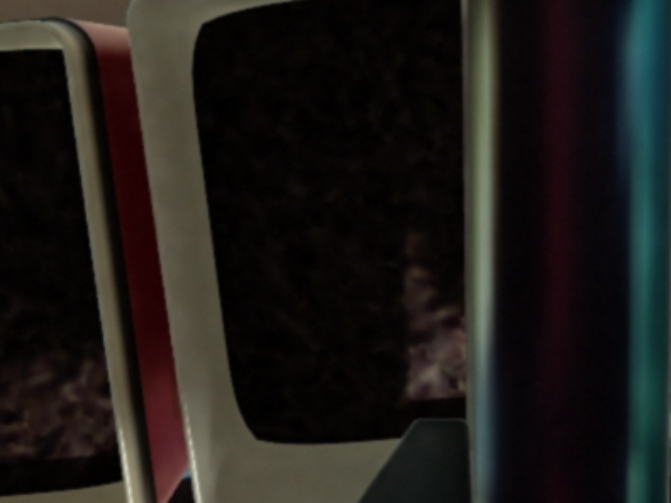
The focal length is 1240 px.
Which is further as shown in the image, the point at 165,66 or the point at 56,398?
the point at 56,398

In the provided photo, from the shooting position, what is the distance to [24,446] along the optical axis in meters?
0.246

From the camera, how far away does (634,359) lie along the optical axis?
2.65 inches

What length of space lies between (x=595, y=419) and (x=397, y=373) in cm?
17.1

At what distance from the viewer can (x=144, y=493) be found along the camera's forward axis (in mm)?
218

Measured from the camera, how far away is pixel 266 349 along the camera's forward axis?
24.2 centimetres

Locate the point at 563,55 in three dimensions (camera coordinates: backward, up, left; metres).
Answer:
(-0.066, 0.011, -0.012)

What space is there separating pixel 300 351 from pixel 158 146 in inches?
2.17

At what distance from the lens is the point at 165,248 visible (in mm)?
204

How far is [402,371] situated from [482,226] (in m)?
0.173

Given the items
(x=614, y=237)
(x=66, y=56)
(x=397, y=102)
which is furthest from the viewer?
(x=397, y=102)

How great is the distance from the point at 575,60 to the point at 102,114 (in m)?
0.155

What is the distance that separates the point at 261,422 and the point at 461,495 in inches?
6.51

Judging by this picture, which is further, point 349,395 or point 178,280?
point 349,395

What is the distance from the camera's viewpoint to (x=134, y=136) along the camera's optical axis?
231 millimetres

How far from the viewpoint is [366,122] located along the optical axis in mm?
233

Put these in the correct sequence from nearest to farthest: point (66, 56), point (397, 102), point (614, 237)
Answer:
point (614, 237), point (66, 56), point (397, 102)

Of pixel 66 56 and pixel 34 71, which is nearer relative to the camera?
pixel 66 56

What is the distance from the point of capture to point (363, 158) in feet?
0.769

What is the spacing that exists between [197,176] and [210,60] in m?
0.022

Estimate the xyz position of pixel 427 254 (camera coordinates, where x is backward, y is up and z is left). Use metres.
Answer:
(-0.235, -0.001, -0.017)

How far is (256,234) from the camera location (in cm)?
23.9

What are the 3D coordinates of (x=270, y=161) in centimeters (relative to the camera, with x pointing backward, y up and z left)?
(-23.8, 1.7, 1.2)
